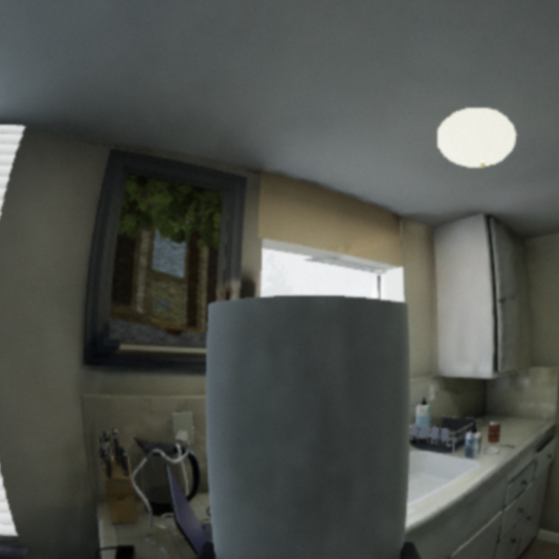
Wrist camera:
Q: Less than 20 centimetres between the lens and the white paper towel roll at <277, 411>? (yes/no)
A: Yes.
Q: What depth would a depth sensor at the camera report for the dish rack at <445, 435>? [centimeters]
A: Approximately 135.4 centimetres.
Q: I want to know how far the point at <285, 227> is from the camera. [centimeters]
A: Approximately 141.9 centimetres.
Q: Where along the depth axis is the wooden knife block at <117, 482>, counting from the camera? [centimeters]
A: Approximately 77.5 centimetres.
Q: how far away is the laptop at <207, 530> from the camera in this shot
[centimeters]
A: Approximately 74.4 centimetres.
